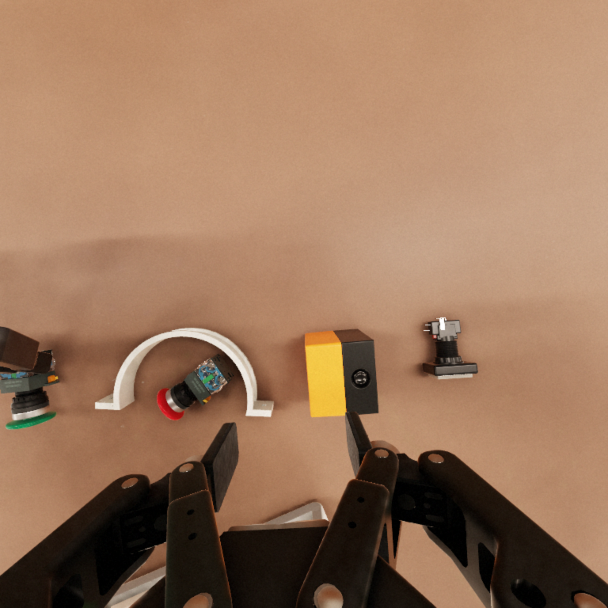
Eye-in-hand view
Estimate the camera's range to the black push switch at (450, 358). (in cm)
I'd estimate 30 cm.
Could you work out the distance between the orange button box at (334, 366) and the surface at (128, 442)? (in cm)
About 28 cm, straight-line.
Which one is more distant from the lens: the red push button at (178, 402) or the orange button box at (334, 366)?
The red push button is the farther one.
Quick one: depth of the white pipe clamp at (131, 365)? (in cm)
Roughly 31 cm.
